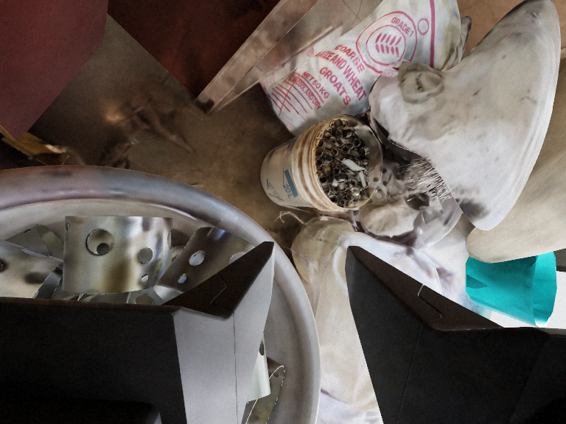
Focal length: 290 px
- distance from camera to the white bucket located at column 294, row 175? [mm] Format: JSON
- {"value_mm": 882}
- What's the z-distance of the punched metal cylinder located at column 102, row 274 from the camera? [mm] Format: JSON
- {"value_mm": 266}
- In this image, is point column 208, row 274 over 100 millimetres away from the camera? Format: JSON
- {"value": true}
